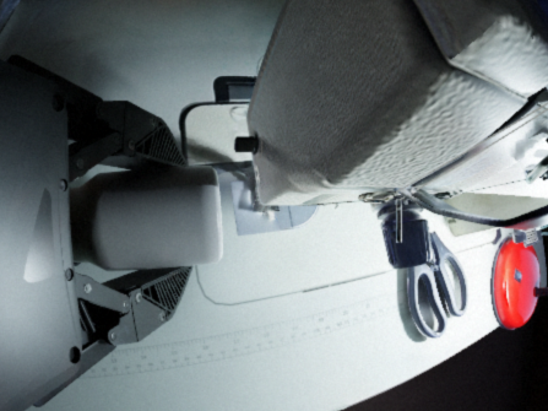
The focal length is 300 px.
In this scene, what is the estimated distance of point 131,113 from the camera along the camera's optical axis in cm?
12.2

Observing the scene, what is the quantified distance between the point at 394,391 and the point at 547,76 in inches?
54.10

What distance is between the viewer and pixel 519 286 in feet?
1.01

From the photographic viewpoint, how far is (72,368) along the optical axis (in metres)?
0.06

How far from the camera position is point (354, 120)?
0.246 feet

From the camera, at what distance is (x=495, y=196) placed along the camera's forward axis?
248 millimetres

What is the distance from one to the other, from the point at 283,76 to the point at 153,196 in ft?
0.28

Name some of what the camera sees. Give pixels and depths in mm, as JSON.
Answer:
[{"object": "white industrial sewing machine", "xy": [513, 71], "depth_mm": 43}, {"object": "dark handled scissors", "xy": [439, 248], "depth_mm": 286}]

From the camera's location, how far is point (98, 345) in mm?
95

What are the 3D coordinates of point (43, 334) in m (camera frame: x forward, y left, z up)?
(0.053, 0.057, -0.030)

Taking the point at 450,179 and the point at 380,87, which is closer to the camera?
the point at 380,87

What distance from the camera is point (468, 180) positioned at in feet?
0.33

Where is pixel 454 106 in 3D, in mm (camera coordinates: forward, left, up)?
(54, -38, 22)

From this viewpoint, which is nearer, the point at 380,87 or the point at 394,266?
the point at 380,87

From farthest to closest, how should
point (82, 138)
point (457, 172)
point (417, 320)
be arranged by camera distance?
point (417, 320) → point (82, 138) → point (457, 172)

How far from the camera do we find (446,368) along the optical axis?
114.5cm

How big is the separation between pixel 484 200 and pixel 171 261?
0.988 feet

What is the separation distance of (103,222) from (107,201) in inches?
0.41
